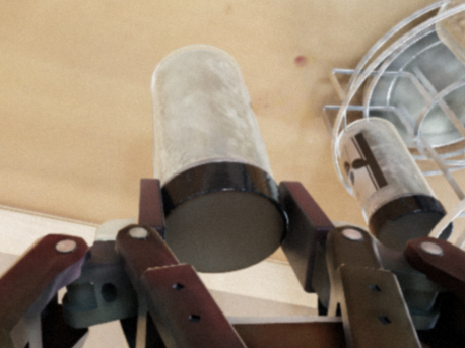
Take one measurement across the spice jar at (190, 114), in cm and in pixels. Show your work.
Physical span ~ 4.0 cm
Opposite edges: (152, 118), (253, 110)
Span in pixels = sqrt((253 - 152)**2 + (118 - 110)**2) = 101 px
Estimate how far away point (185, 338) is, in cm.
8.2
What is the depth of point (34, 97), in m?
0.35
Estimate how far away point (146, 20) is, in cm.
31.0
